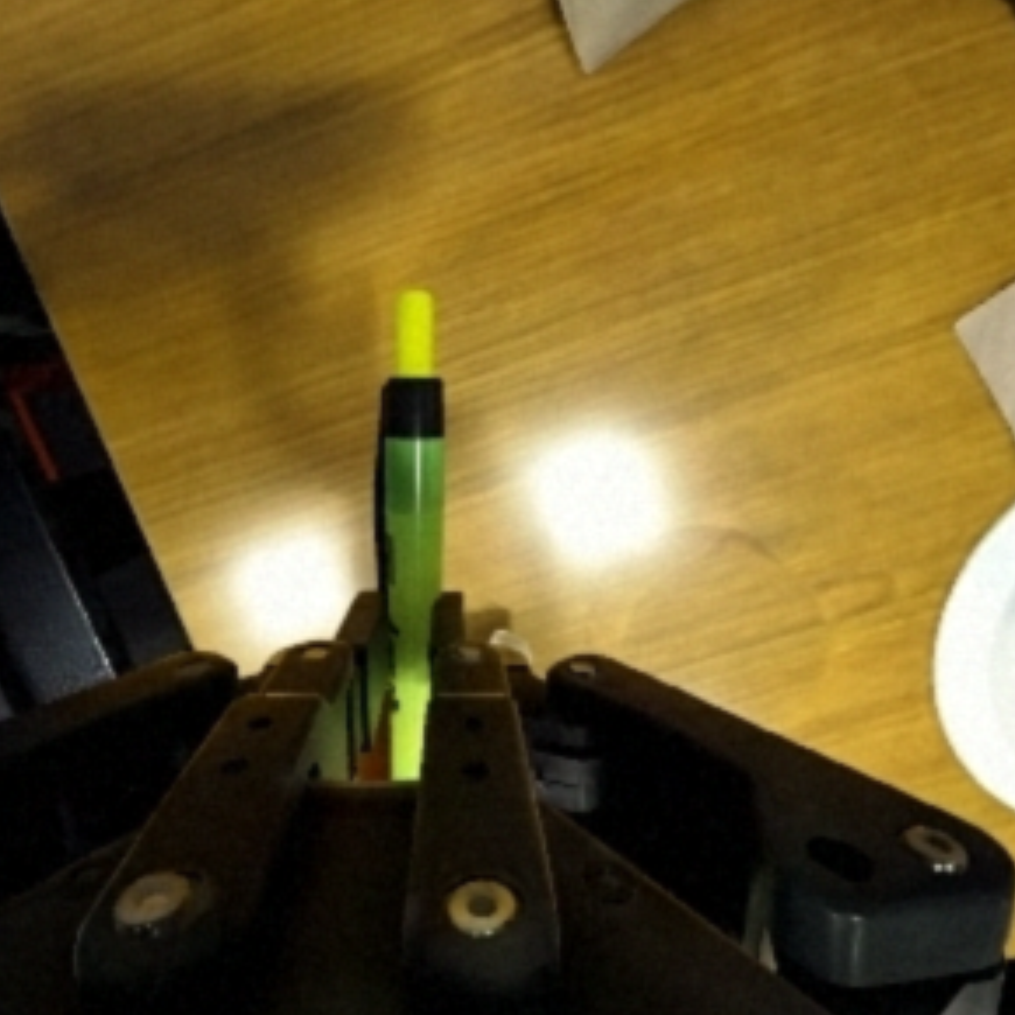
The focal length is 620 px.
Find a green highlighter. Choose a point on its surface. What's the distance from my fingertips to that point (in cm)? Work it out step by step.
Where the fingertips would meet: at (411, 629), depth ≈ 15.0 cm
Green highlighter: at (411, 540), depth ≈ 13.5 cm
Forward = object depth - fingertip depth = 13.5 - 15.0 = -1.5 cm
Right of the fingertips ≈ 0.1 cm
Down from the fingertips ≈ -2.2 cm
Distance = sqrt(forward^2 + right^2 + down^2) = sqrt((-1.5)^2 + 0.1^2 + (-2.2)^2) = 2.7 cm
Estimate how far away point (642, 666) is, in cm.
28.2
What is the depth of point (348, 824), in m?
0.067
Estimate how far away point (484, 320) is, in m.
0.254
